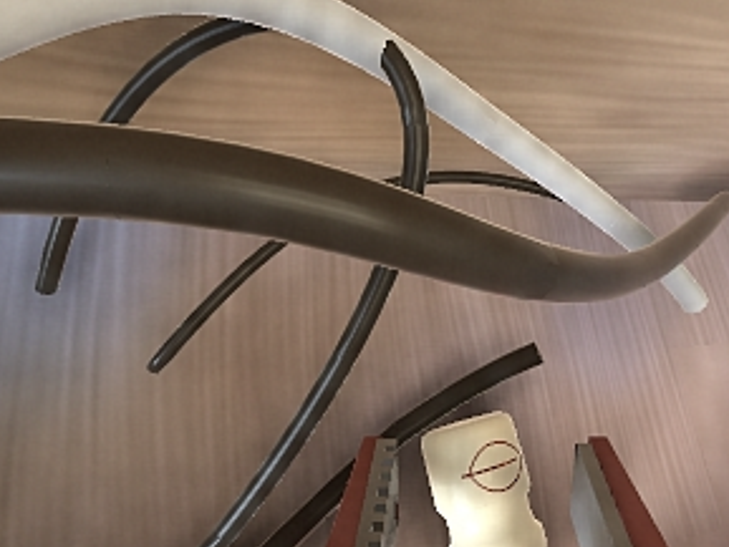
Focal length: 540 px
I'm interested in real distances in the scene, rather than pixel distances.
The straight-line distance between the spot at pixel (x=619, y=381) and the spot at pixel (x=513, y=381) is 4 cm.
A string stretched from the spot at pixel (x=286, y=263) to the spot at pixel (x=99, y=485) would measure 6 cm.
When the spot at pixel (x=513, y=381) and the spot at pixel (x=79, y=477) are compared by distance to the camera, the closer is the spot at pixel (x=79, y=477).
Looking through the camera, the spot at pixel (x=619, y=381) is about 16 cm away.
